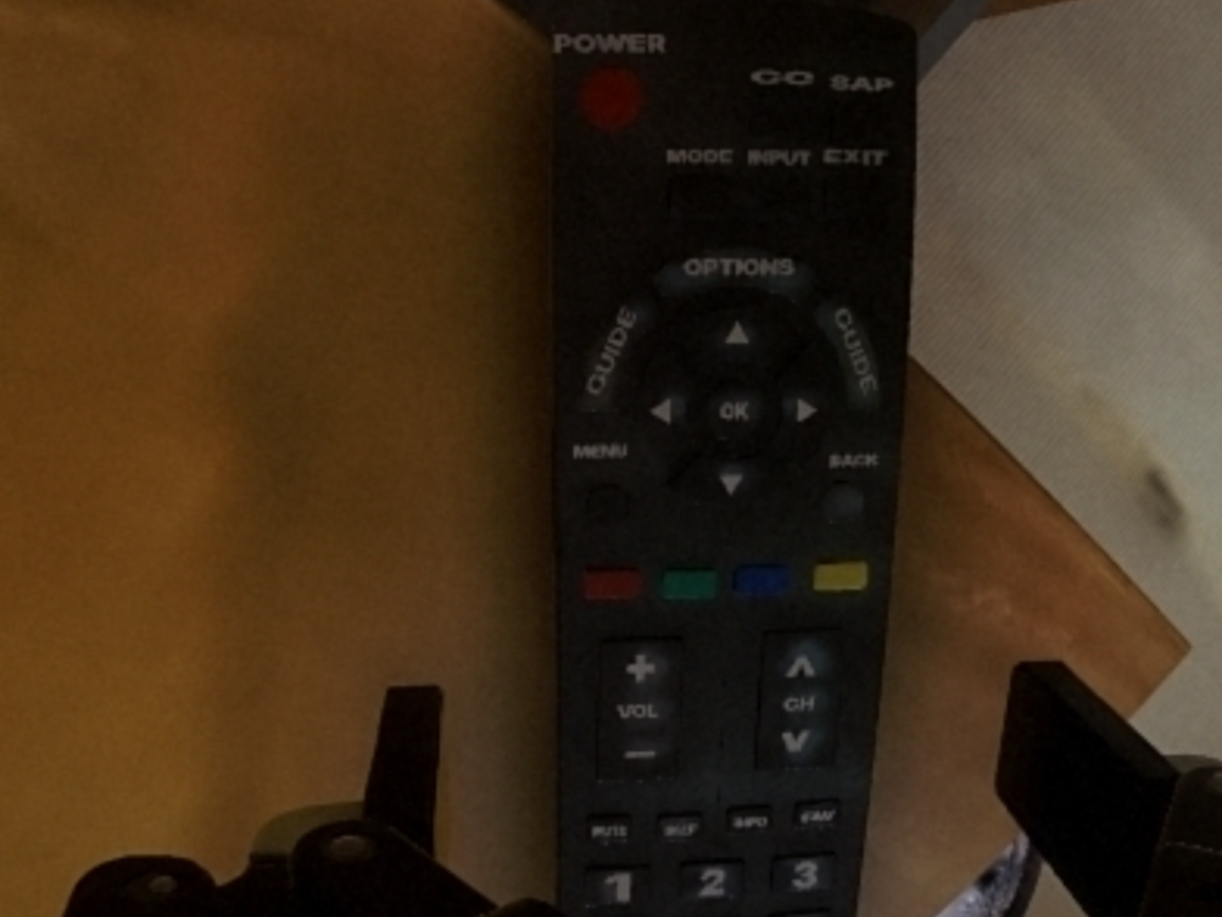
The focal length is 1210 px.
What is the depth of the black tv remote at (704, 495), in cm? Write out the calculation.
Real size ≈ 4.7 cm
Edge pixels: (552, 495), (897, 495)
Size in pixels = 897 − 552 = 345 px
Depth = focal length × real size ÷ size in pixels = 1210 × 4.7 ÷ 345 = 16.5 cm
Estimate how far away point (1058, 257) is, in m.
0.92
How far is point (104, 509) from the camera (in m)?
0.18
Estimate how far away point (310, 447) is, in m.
0.18
